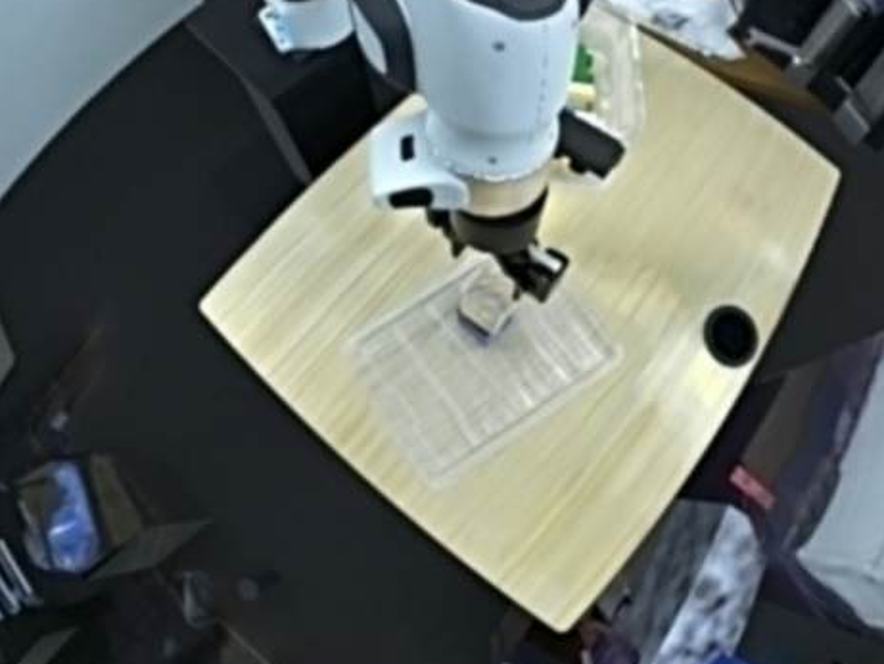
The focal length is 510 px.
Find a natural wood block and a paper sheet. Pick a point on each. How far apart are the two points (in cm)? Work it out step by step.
Natural wood block: at (482, 304), depth: about 55.7 cm
Paper sheet: at (720, 45), depth: about 85.2 cm
Offset across the image: about 72.7 cm
Depth offset = 85.2 - 55.7 = 29.5 cm
Straight-line distance = sqrt(offset across the image^2 + depth offset^2) = sqrt(72.7^2 + 29.5^2) = 78.5 cm
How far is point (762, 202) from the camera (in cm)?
70.8
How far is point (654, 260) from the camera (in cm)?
68.1
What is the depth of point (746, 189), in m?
0.717
